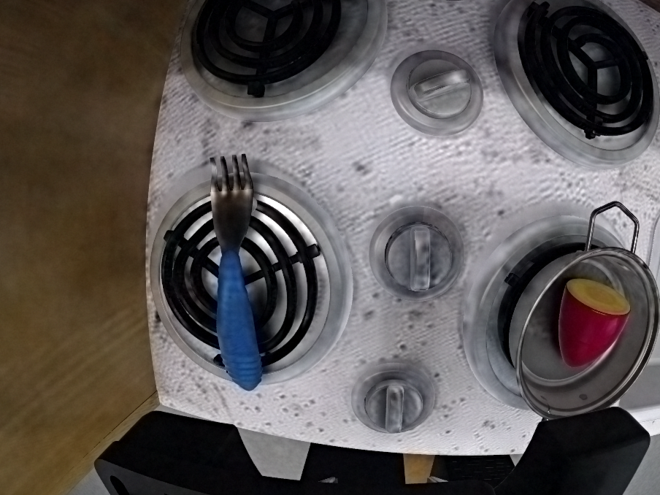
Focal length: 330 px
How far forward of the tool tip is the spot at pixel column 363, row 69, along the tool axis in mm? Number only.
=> 72
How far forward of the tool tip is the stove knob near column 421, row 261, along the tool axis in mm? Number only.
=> 53
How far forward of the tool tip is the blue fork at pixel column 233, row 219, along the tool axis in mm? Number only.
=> 53
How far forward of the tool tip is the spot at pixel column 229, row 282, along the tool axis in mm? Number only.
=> 39
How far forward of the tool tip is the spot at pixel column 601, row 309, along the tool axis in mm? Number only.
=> 17
